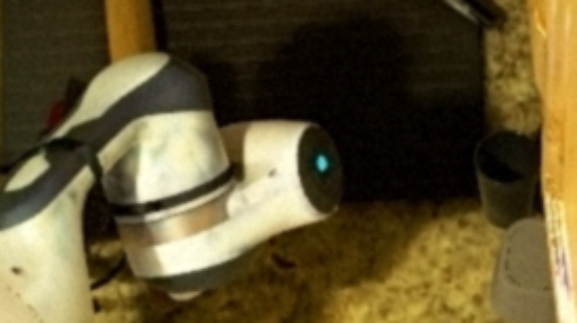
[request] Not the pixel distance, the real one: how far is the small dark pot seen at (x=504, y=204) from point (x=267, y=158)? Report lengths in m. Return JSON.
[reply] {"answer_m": 0.35}
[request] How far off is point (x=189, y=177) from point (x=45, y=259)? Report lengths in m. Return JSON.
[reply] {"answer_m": 0.19}
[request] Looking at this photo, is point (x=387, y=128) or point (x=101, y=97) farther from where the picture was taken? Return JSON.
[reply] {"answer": "point (x=387, y=128)"}
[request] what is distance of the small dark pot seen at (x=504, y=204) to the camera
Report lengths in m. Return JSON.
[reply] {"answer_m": 3.11}
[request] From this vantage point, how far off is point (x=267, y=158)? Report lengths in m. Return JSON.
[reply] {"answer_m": 2.82}
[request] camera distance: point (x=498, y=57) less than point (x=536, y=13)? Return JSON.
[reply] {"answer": false}
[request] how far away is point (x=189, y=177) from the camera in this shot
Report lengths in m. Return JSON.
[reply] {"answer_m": 2.77}
